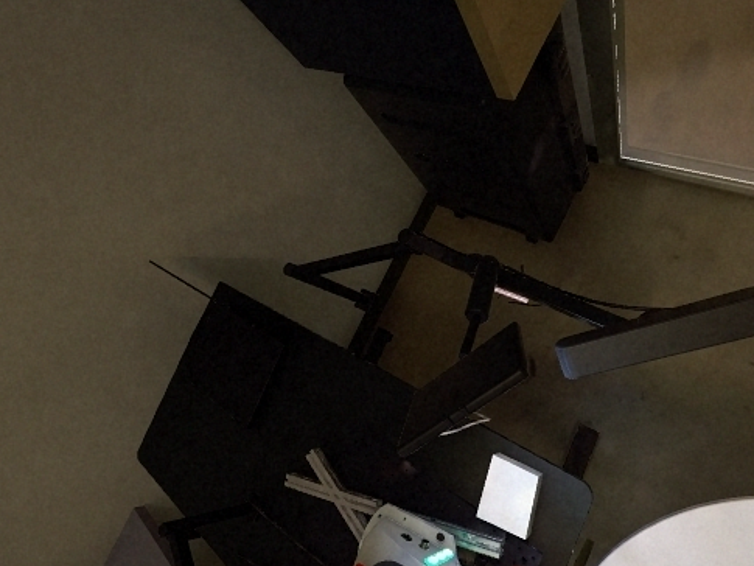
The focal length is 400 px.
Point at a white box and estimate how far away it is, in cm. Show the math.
Position in the image: (502, 485)
Opposite edges: (483, 488), (536, 502)
Size in pixels = sqrt((536 - 483)^2 + (502 - 488)^2) = 55 px
Real size ≈ 9.2 cm
Depth = focal length * real size / size in pixels = 400 * 9.2 / 55 = 66.9 cm
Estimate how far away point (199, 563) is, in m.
1.680
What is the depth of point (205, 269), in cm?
122.0
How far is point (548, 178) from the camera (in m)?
1.332
